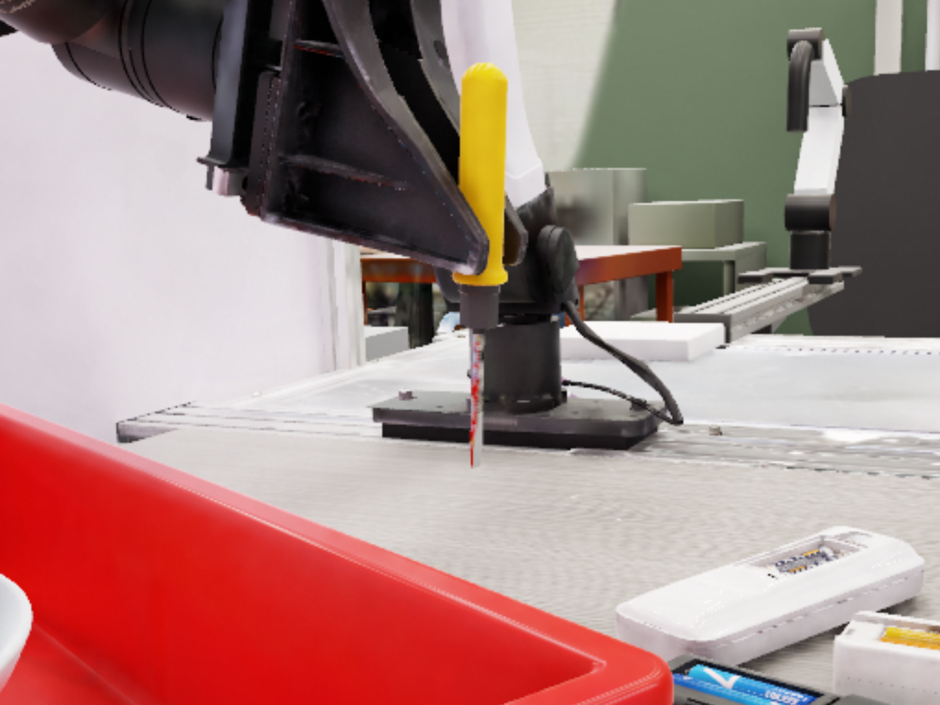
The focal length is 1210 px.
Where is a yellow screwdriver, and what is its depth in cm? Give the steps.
Position in the image: (473, 314)
Edges: (480, 63), (480, 466)
Apparent size = 466 − 63 = 403 px
Real size ≈ 14.1 cm
Depth = focal length × real size / apparent size = 1210 × 14.1 / 403 = 42.3 cm
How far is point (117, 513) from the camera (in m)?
0.413
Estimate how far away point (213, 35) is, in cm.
42.9
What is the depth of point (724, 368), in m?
1.092
